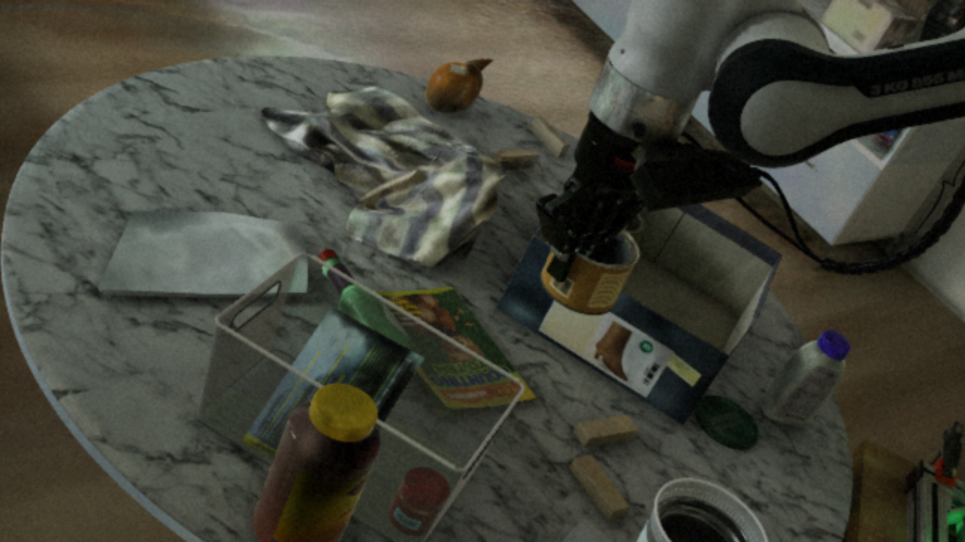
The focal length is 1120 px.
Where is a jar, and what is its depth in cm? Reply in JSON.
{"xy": [309, 484], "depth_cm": 90.6}
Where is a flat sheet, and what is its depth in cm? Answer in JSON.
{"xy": [188, 245], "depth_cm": 120.2}
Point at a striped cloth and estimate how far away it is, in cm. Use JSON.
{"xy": [417, 205], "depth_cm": 140.4}
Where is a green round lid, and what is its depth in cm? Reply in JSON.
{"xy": [728, 421], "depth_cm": 138.1}
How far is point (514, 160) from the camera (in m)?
1.63
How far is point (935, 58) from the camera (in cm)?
83.9
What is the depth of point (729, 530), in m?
1.06
